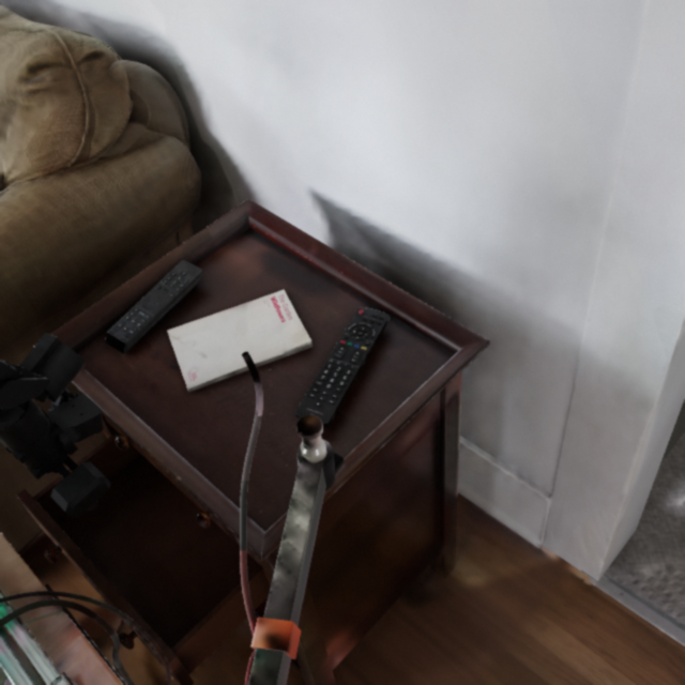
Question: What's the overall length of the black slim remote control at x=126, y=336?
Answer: Looks like 0.181 m.

